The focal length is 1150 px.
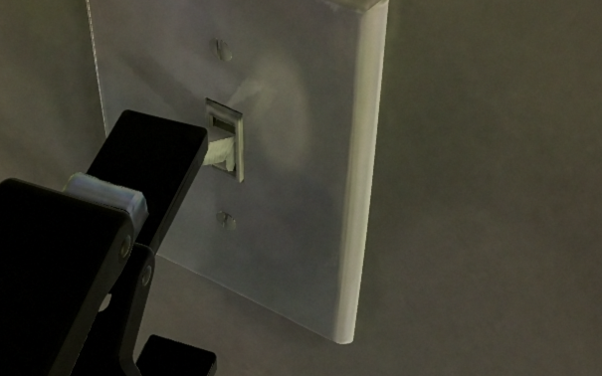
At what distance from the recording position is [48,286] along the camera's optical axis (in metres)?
0.20

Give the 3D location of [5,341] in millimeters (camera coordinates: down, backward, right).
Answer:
(27, -199, -52)

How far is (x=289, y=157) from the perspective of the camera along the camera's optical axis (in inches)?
11.11

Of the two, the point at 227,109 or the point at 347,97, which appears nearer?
the point at 347,97

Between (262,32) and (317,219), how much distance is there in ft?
0.18

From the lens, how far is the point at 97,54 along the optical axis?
0.966 feet

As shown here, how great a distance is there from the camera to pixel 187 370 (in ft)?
1.08

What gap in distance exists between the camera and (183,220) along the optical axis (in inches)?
12.83

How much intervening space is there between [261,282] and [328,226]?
0.141 ft

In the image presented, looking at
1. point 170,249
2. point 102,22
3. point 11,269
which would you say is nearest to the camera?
point 11,269

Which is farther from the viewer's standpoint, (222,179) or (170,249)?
(170,249)

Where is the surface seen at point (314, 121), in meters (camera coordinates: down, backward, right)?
(-0.015, -0.267, 0.003)

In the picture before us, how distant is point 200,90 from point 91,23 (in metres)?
0.03

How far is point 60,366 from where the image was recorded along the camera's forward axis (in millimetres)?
201

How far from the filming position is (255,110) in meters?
0.28

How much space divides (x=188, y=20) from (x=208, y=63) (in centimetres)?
1.2

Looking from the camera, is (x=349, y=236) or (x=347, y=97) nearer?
(x=347, y=97)

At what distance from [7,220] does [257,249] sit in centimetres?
11.2

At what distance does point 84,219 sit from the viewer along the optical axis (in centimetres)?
21.4

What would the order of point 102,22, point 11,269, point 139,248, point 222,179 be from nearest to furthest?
1. point 11,269
2. point 139,248
3. point 102,22
4. point 222,179

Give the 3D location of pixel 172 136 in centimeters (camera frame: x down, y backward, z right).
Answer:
(-1.2, -26.4, -2.9)

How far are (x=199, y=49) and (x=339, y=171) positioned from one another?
0.04 meters

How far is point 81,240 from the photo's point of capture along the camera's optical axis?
21.1 cm
